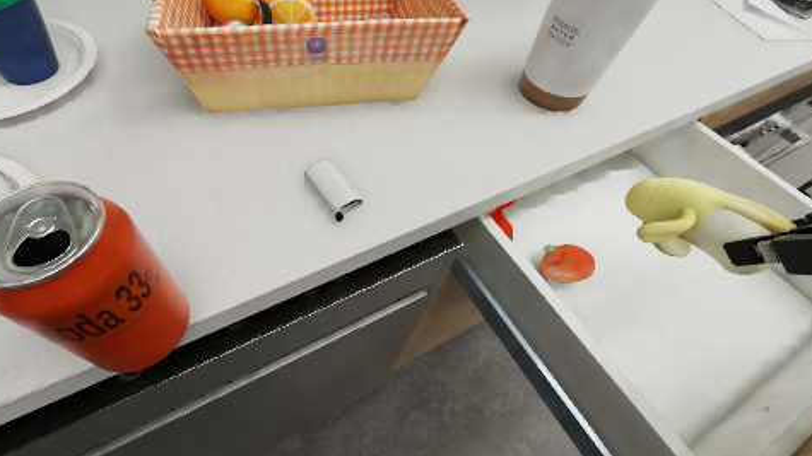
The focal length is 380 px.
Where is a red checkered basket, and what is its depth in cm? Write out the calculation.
Position in the image: (344, 48)
Edges: (147, 20), (466, 13)
Size in the image = sqrt((466 - 147)^2 + (20 - 13)^2) = 319 px
True size: about 26.3 cm
Distance from the camera = focal length * true size / size in the image = 380 * 26.3 / 319 = 31.3 cm
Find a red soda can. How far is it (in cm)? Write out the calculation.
Position in the image: (76, 260)
Edges: (43, 337), (116, 205)
Size in the image = sqrt((116 - 43)^2 + (337 - 205)^2) = 151 px
True size: about 6.8 cm
Distance from the camera = focal length * true size / size in the image = 380 * 6.8 / 151 = 17.1 cm
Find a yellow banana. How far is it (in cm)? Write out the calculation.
Position in the image: (679, 210)
Edges: (700, 249), (717, 188)
Size in the image = sqrt((717 - 700)^2 + (249 - 188)^2) = 63 px
True size: about 5.8 cm
Distance from the camera = focal length * true size / size in the image = 380 * 5.8 / 63 = 35.0 cm
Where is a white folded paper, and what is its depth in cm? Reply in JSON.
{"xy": [766, 28], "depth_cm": 56.5}
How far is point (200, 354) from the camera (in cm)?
31.3
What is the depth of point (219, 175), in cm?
34.4
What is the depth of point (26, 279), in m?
0.157
